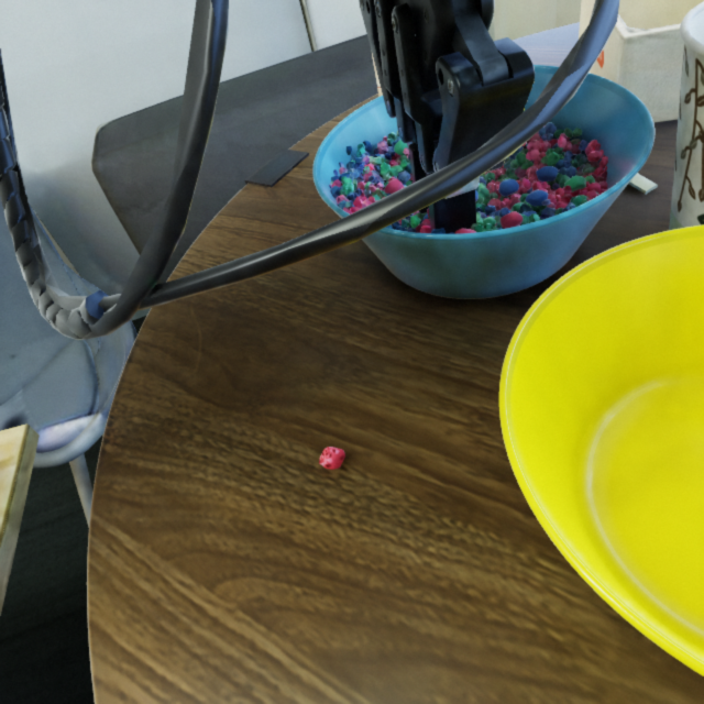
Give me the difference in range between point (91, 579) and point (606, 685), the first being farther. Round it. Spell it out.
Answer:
six centimetres
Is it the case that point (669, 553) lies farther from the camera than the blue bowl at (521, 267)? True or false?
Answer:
false
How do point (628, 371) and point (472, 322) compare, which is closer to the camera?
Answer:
point (628, 371)
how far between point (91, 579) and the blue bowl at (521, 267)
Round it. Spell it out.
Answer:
twenty-four centimetres
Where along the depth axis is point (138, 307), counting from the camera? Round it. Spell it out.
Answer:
thirteen centimetres
